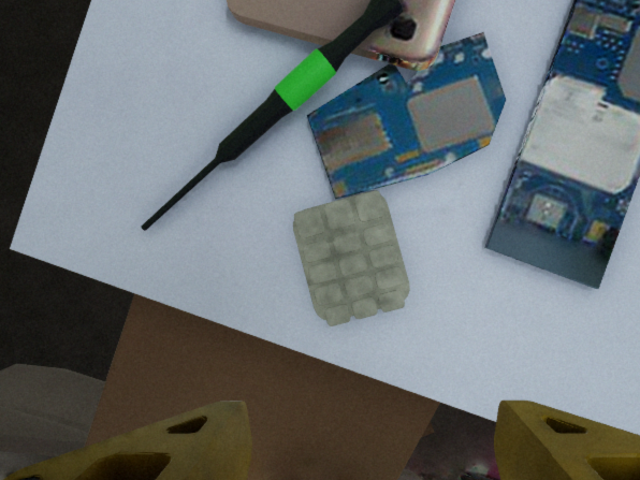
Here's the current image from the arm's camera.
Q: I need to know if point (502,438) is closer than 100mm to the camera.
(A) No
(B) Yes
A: B
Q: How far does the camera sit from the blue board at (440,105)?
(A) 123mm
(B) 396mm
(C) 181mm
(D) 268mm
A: C
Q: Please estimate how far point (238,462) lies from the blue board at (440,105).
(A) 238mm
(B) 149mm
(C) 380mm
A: B
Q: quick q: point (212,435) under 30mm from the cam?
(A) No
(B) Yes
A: A
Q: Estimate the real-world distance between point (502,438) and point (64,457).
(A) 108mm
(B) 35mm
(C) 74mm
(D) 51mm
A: C
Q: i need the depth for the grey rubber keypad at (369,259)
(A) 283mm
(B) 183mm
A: B
